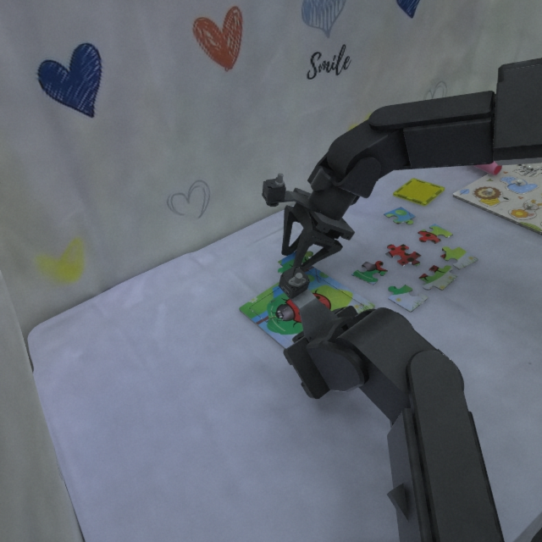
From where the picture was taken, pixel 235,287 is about 72 centimeters away.
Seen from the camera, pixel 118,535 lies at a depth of 45 centimeters.
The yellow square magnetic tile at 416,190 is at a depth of 87 centimeters.
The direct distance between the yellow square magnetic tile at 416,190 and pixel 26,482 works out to 79 centimeters.
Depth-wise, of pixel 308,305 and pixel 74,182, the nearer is pixel 308,305.
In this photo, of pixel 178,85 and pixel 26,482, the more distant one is pixel 178,85.
